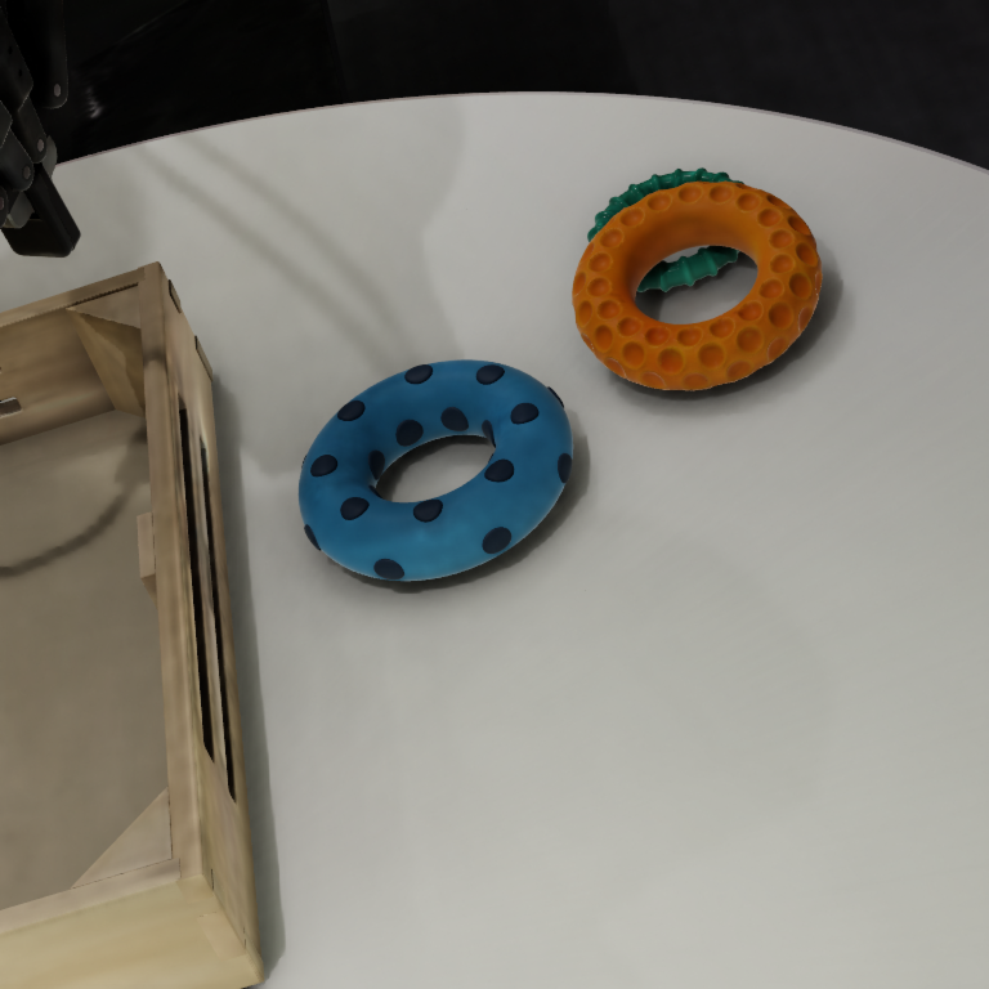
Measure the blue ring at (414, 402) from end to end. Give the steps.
Actual span ~ 9.6 cm
Endpoints: (301, 514), (570, 425)
Span in pixels = sqrt((570 - 301)**2 + (514 - 425)**2) = 283 px
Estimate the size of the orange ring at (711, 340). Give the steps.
Actual span ~ 8.7 cm
Endpoints: (575, 318), (818, 254)
Span in pixels = sqrt((818 - 575)**2 + (318 - 254)**2) = 251 px
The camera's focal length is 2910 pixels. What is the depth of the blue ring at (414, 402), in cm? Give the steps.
Depth = focal length * actual span / span in pixels = 2910 * 9.6 / 283 = 98.7 cm
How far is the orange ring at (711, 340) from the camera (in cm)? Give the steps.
Depth = focal length * actual span / span in pixels = 2910 * 8.7 / 251 = 100.9 cm
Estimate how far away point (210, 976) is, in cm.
86.5
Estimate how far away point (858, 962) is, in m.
0.814
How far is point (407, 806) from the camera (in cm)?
90.6
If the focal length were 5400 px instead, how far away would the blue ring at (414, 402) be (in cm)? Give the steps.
Depth = focal length * actual span / span in pixels = 5400 * 9.6 / 283 = 183.2 cm
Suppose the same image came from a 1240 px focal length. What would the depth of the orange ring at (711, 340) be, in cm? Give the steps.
Depth = focal length * actual span / span in pixels = 1240 * 8.7 / 251 = 43.0 cm
